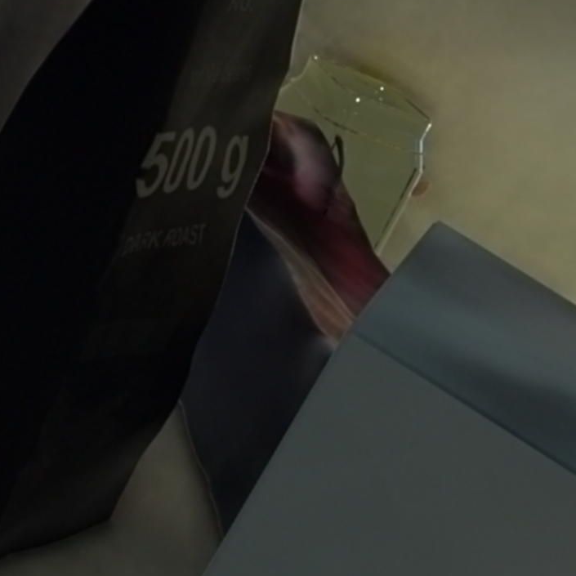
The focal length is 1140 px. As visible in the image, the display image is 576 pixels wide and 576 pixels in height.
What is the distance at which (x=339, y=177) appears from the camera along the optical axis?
18.19 inches

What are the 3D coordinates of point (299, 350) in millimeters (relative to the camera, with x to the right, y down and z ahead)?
(3, 19, 341)

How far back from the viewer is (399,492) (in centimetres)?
18.1

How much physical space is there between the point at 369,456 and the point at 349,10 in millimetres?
430

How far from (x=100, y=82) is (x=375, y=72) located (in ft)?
1.19

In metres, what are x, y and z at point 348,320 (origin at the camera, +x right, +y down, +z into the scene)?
(0.020, 0.011, 0.375)

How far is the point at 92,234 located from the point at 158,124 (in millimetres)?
28

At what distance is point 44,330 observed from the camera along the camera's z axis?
9.92 inches

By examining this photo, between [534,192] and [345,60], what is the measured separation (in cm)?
11.7

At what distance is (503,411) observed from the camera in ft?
0.58

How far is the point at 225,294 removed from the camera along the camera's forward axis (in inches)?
15.06

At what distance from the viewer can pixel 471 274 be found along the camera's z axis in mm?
224

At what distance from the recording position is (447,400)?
0.570 ft

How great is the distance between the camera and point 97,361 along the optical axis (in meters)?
0.26

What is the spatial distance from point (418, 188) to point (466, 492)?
14.13 inches

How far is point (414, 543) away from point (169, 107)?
0.334 feet

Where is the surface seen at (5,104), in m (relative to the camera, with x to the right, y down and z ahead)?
(-0.074, -0.048, 0.303)

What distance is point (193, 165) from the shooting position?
0.26 meters
